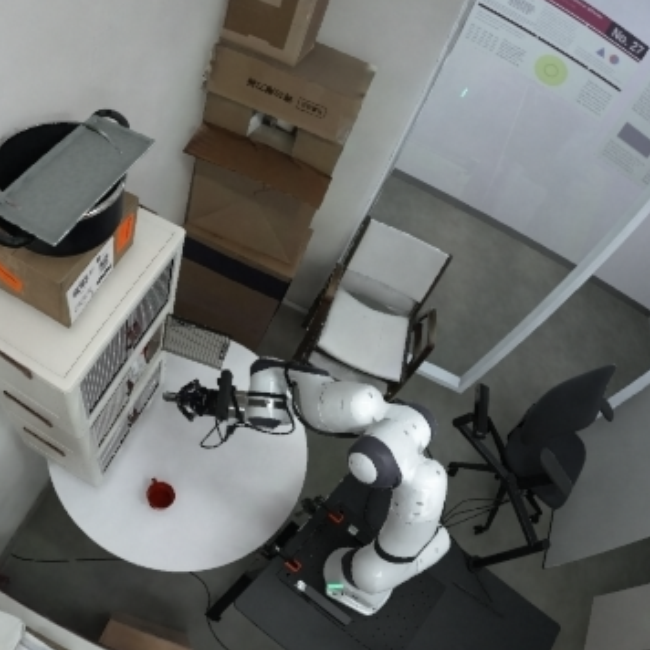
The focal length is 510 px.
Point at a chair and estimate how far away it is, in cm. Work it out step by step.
Location: (400, 258)
Endpoints: (352, 368), (414, 237)
Span in pixels = √((414 - 352)² + (368 - 237)²) = 145 px
Physical span ≈ 66.5 cm
Depth = focal length × physical span / span in pixels = 510 × 66.5 / 145 = 233.9 cm
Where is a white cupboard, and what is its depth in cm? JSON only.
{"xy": [84, 428], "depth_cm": 106.1}
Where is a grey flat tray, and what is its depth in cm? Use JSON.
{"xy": [61, 196], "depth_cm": 78.1}
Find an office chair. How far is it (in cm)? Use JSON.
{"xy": [566, 411], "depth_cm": 184.5}
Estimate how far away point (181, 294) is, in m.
2.625
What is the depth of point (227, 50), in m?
1.577
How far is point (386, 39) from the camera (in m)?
1.682
